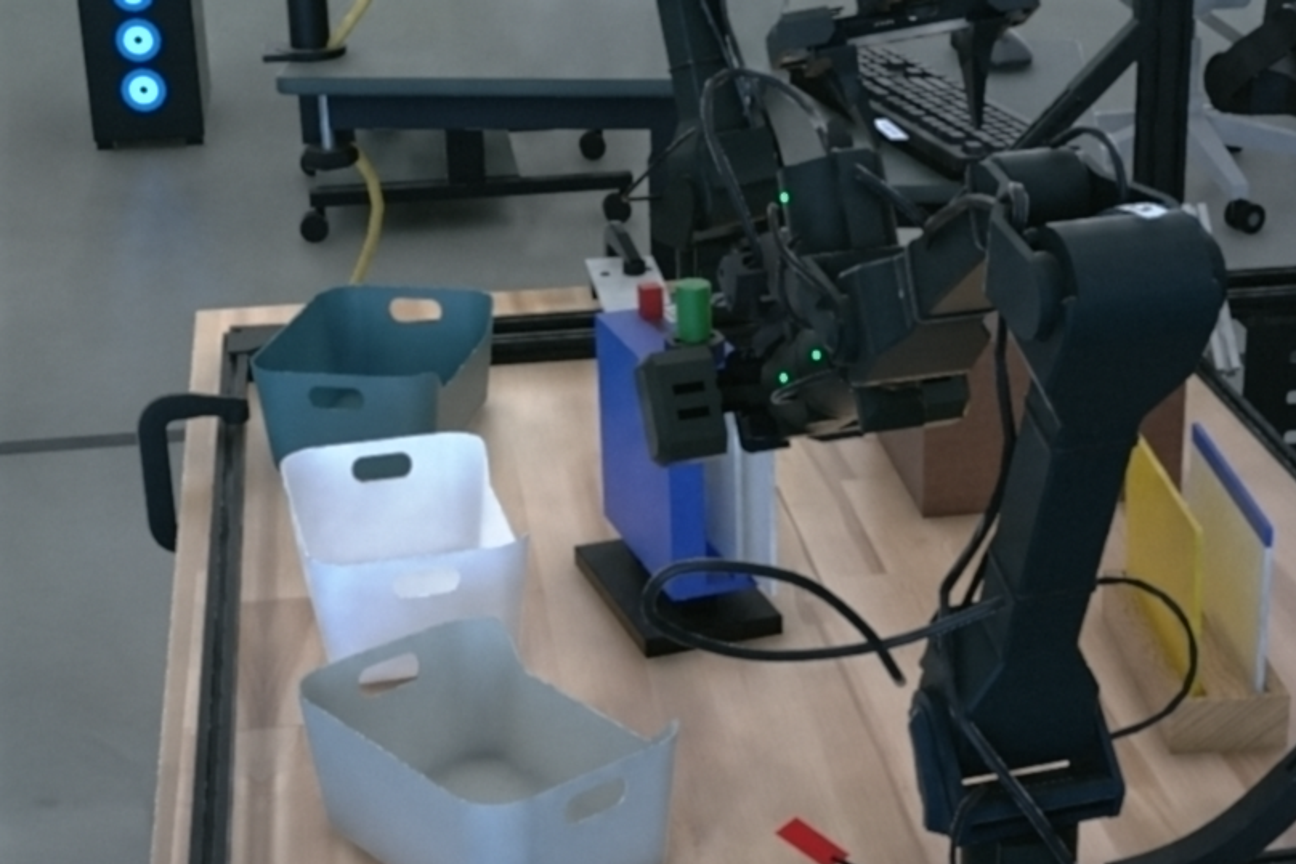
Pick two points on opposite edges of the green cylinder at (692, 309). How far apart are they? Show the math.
Real size ~ 3.8 cm
Edges: (692, 279), (694, 342)
Size in pixels = sqrt((694 - 692)**2 + (342 - 279)**2) = 63 px
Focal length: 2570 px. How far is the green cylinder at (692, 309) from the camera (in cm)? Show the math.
Distance = focal length * real size / size in pixels = 2570 * 3.8 / 63 = 155.0 cm
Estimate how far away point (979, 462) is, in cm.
174.2
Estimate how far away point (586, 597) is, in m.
1.641
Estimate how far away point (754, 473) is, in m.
1.535
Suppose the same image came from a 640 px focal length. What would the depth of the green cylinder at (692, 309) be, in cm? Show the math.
Distance = focal length * real size / size in pixels = 640 * 3.8 / 63 = 38.6 cm
